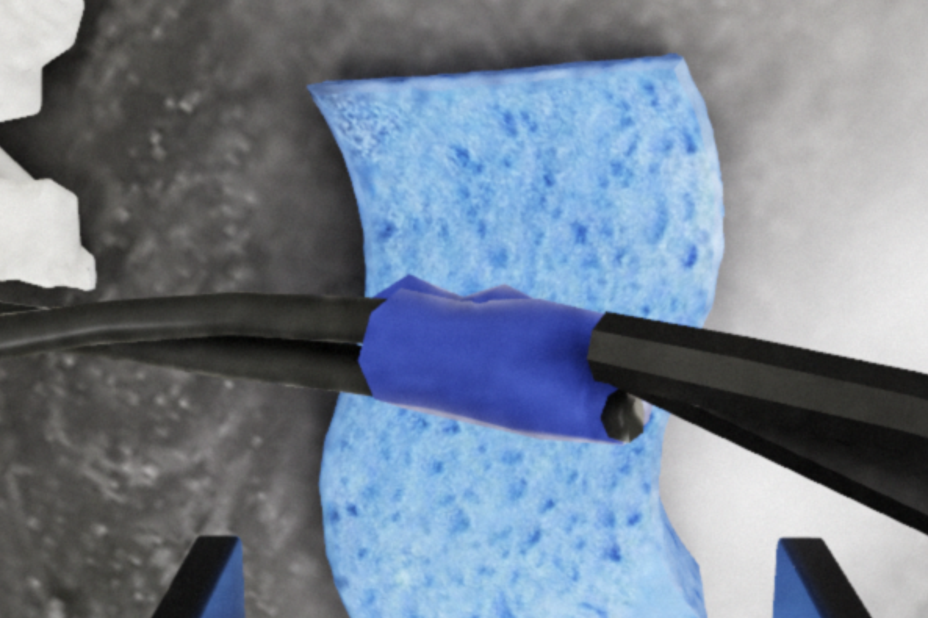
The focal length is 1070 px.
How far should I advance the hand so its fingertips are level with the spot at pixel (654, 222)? Estimated 1.8 centimetres.
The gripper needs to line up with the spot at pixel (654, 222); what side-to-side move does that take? It comes to 2.7 centimetres right.
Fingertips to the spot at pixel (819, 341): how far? Estimated at 8.5 centimetres.
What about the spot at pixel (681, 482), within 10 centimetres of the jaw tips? Yes.
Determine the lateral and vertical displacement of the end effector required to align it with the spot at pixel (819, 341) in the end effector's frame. Shift 6.7 centimetres right and 2.6 centimetres up.
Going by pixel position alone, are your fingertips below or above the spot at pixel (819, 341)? In the photo, the fingertips are below the spot at pixel (819, 341).
